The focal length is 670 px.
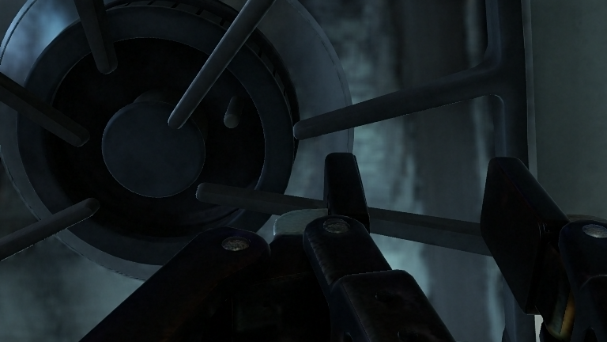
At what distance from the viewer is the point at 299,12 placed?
298 mm

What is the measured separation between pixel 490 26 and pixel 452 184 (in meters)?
0.085

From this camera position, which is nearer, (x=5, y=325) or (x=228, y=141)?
(x=228, y=141)

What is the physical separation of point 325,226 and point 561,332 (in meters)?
0.050

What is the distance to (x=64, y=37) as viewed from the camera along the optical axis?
26.4cm

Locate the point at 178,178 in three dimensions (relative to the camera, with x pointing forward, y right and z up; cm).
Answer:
(28.2, -5.3, -0.3)

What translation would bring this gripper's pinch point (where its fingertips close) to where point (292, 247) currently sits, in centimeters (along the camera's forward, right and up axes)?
(-4.4, -3.1, -0.9)

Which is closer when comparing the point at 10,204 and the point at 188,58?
the point at 188,58

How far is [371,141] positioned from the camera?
327mm

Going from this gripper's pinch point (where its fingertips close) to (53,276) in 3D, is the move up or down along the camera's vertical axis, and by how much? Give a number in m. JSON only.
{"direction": "down", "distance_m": 0.051}

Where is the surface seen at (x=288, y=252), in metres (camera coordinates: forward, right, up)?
(0.125, -0.003, -0.015)

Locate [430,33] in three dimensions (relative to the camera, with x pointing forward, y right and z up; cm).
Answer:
(28.2, 5.3, 5.8)

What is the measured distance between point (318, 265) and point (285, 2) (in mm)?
204

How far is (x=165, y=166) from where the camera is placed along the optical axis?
280mm

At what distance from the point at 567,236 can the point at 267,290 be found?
5.6 cm

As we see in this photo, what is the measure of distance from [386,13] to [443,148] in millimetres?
66

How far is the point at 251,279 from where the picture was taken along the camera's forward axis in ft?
0.370

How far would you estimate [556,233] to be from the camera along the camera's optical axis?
5.21 inches

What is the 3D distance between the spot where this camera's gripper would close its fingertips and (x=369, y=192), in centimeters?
16.8

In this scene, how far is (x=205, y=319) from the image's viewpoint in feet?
0.336

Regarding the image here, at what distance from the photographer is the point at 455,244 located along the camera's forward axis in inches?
10.22

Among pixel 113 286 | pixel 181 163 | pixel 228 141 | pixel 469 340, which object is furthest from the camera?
pixel 113 286

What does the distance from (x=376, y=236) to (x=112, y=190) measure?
0.440 feet

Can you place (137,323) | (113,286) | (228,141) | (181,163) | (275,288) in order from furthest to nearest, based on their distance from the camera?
(113,286) → (228,141) → (181,163) → (275,288) → (137,323)

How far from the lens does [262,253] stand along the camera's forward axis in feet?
0.379

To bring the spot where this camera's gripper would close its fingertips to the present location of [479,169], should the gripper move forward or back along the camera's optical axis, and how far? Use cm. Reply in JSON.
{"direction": "forward", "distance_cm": 11.4}
